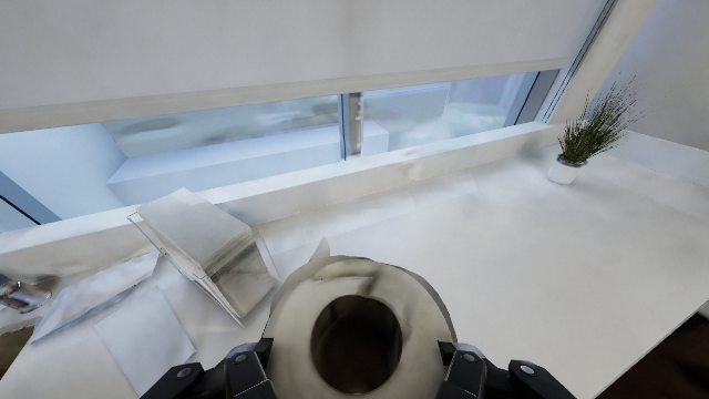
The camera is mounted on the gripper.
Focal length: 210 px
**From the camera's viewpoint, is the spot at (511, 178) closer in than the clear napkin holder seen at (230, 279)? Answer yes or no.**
no

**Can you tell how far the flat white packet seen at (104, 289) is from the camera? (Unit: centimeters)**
43.2

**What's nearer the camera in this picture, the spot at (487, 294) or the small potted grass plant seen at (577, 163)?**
spot at (487, 294)

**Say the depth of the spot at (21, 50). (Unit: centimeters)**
32.4

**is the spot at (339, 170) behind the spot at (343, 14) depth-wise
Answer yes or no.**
yes

